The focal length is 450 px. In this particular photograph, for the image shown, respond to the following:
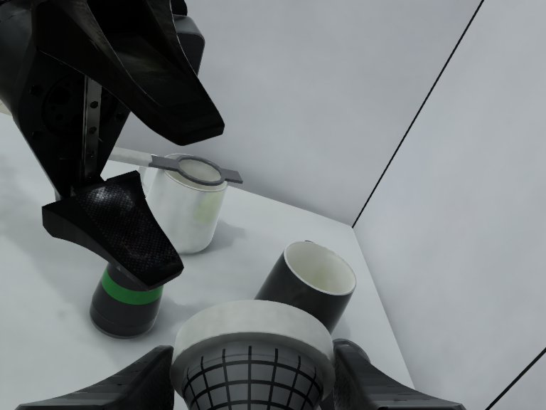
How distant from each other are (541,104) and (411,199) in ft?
0.70

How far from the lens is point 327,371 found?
0.16 m

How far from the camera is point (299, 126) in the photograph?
69.8 centimetres

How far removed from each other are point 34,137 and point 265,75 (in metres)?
0.48

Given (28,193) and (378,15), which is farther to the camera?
(378,15)

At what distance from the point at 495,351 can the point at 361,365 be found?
33.5 centimetres

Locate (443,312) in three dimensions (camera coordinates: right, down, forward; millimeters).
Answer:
(189, 118, 501)

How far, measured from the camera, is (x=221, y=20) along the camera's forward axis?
62.3cm

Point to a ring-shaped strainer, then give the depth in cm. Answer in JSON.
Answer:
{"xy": [167, 165], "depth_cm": 51.0}

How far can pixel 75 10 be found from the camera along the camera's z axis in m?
0.16

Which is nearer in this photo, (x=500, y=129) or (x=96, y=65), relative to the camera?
(x=96, y=65)

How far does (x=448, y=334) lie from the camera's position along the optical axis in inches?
19.04

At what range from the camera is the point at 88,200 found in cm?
23.8

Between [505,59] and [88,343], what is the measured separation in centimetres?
54.1

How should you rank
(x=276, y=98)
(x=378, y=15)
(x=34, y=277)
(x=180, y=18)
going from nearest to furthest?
(x=180, y=18)
(x=34, y=277)
(x=378, y=15)
(x=276, y=98)

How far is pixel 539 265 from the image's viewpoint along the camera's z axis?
40.3 centimetres

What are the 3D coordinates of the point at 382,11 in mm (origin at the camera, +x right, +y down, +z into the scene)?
(149, -264, 619)

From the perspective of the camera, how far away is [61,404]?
0.11 metres
